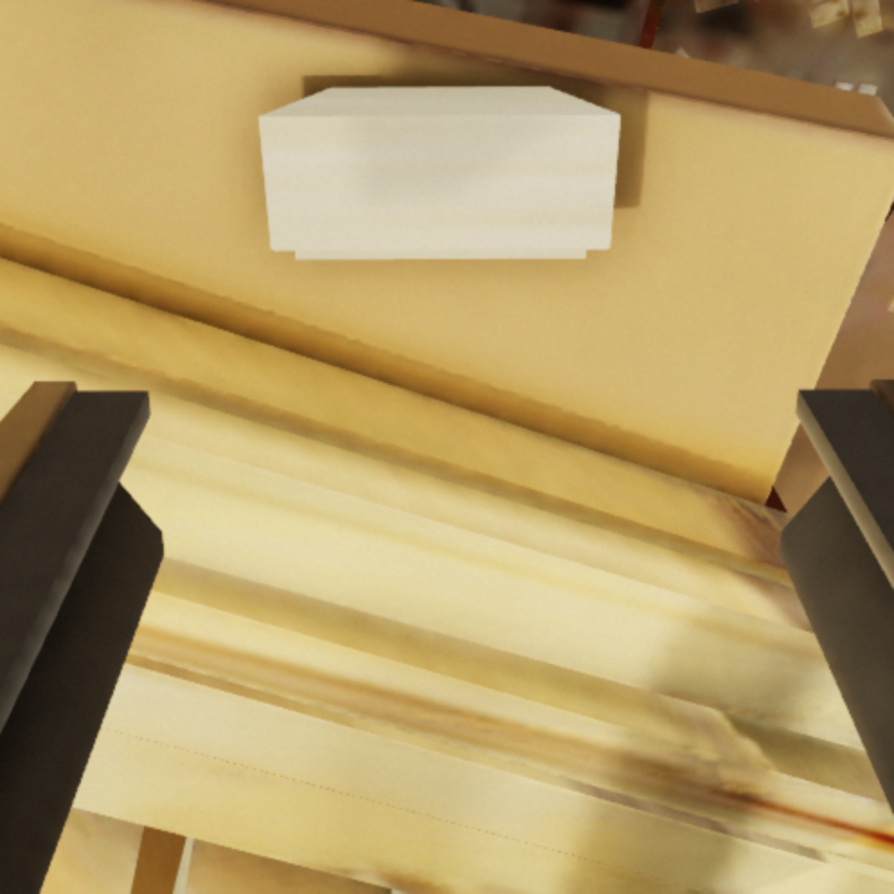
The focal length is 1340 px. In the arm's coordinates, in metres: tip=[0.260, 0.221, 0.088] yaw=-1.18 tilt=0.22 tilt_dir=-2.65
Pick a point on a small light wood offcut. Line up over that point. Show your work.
Small light wood offcut: pixel (486, 164)
Spot straight below the gripper: (458, 219)
Offset right in the picture: about 0.003 m
Offset up in the picture: about 0.008 m
Picture right, in the arm's axes = (cos(yaw), sin(yaw)) = (cos(-1.18), sin(-1.18)) = (0.381, -0.925)
Picture up, in the arm's axes = (-sin(yaw), cos(yaw)) = (0.925, 0.381)
Move = offset right * picture right + offset up * picture up = 0.003 * (0.381, -0.925) + 0.008 * (0.925, 0.381) = (0.009, 0.000) m
Goal = tip + move = (0.260, 0.221) + (0.009, 0.000) = (0.269, 0.221) m
Length of the move = sqrt(0.009^2 + 0.000^2) = 0.009 m
Already lined up (within 0.02 m)? 0.009 < 0.02, so yes
